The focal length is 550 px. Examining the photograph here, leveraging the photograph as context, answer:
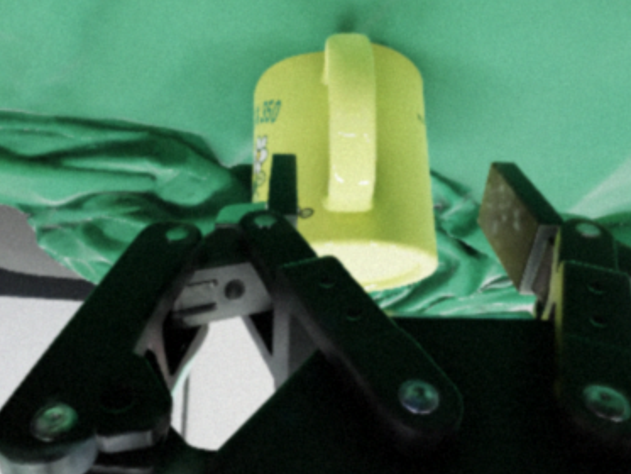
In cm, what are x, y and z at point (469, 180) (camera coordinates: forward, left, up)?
(38.7, -10.8, 4.0)

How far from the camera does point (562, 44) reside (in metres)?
0.25

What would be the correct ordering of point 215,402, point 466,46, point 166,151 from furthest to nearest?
point 215,402
point 166,151
point 466,46

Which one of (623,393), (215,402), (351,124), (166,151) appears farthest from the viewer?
(215,402)

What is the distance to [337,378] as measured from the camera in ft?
0.28

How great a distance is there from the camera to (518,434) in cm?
7.9

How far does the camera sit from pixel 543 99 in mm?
292

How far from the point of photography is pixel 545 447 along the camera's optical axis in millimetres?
77

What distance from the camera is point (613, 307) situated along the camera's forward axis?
94 mm

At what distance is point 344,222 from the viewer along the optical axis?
0.21m

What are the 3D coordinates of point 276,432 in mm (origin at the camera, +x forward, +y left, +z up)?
(77, 5, -27)

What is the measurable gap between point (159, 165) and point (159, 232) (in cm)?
19.8

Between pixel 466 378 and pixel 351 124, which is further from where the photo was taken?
pixel 351 124

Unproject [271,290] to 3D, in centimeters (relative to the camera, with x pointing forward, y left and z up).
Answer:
(10.7, 0.9, -1.0)

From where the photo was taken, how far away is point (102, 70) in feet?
0.86

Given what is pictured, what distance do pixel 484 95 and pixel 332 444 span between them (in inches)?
9.82

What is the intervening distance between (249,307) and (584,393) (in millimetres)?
69

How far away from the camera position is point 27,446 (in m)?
0.07

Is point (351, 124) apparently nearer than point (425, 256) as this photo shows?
Yes

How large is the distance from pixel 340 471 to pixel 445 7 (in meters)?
0.20

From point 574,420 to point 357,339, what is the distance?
0.03 meters

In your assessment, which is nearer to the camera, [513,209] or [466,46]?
[513,209]

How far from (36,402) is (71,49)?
0.20m
